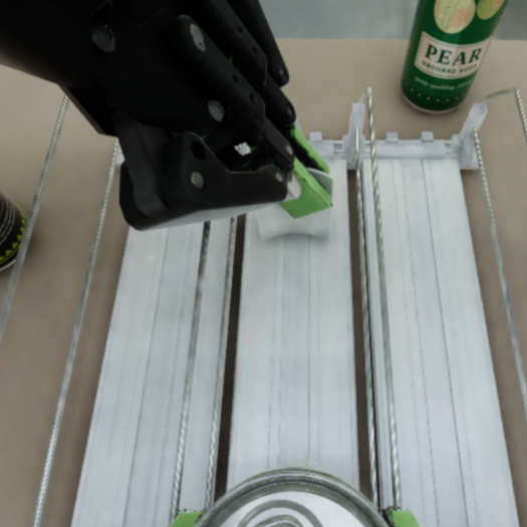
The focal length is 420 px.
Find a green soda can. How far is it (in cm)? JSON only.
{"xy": [442, 34], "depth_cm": 25.3}
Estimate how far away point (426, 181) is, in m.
0.274
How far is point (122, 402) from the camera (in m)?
0.219
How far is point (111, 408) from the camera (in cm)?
21.8
